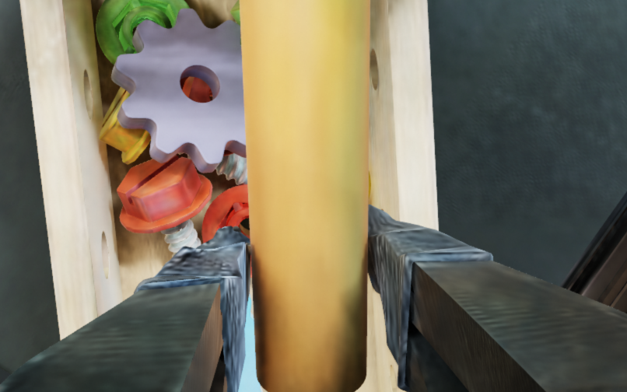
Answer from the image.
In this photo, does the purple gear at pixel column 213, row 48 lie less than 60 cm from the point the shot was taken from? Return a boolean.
true
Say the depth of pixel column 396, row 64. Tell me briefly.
Looks like 25.8 cm.
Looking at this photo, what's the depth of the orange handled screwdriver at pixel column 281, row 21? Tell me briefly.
Roughly 12.0 cm from the viewpoint.
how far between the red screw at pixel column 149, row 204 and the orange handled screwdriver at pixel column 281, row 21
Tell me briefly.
About 17.4 cm, straight-line.
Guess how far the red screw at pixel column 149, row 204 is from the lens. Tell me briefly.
28.4 cm or so.
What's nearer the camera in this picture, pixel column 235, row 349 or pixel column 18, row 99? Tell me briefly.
Pixel column 235, row 349, I think.
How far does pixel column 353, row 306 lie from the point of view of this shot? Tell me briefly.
Close to 14.0 cm.
